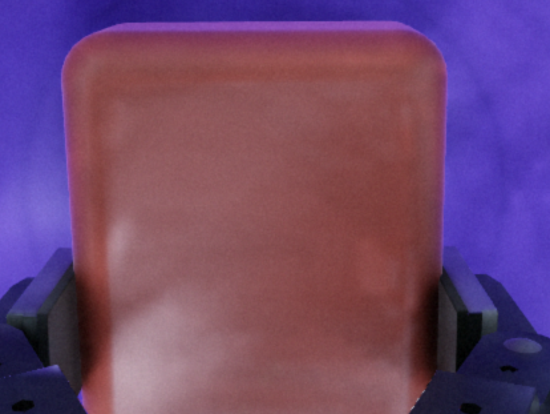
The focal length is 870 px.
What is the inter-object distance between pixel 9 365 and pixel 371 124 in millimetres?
65

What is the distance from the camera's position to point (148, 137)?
0.14 meters

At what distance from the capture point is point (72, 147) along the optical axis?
0.473ft

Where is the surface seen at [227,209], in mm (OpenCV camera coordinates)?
(-8, 0, 144)

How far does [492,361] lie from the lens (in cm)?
12.1

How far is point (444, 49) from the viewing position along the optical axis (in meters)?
0.19

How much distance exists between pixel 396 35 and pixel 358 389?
61 mm

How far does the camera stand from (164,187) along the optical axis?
14.3 centimetres

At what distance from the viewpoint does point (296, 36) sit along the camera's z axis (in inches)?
5.51

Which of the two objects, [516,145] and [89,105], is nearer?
[89,105]

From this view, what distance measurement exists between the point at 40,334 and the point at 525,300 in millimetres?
109

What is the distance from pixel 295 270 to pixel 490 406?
0.05 metres

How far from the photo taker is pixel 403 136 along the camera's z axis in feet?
0.46

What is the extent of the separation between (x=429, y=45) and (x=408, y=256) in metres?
0.04

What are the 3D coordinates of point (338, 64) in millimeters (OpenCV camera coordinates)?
(10, -23, 137)

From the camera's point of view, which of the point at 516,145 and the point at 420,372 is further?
the point at 516,145

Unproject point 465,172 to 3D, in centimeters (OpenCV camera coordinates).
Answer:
(4.3, -0.8, 19.4)

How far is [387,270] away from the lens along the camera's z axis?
146 mm

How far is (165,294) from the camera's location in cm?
14.8

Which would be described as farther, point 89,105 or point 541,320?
point 541,320

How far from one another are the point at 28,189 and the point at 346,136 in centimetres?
8.8
